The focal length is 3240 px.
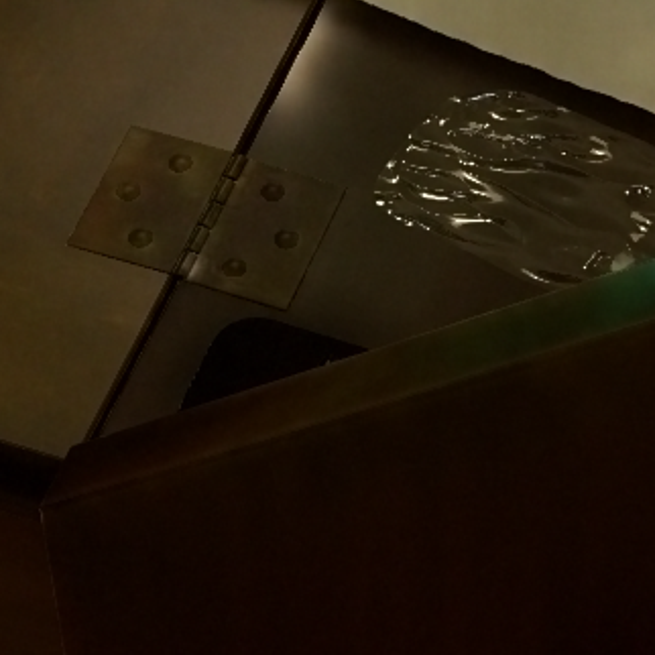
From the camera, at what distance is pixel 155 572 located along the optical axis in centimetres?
76.2

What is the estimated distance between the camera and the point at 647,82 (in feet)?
2.764

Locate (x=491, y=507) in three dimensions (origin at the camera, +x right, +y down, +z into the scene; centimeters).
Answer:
(3.4, 3.8, 68.4)

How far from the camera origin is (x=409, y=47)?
86.3 centimetres

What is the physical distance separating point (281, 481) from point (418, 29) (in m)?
0.198

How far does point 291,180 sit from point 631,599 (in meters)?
0.189

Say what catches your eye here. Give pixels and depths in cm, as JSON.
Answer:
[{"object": "clear wrapper", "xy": [590, 184], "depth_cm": 83.2}]

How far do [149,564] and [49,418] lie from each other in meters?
0.056

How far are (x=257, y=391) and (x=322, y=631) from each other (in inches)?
2.73

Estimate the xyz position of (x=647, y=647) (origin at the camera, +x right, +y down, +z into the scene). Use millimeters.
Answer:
(69, 69, 705)

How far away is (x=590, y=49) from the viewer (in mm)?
853

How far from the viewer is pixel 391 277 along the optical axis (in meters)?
0.819

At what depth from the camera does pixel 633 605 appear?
0.693m

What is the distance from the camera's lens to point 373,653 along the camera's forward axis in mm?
753

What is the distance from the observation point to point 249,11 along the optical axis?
0.872 metres
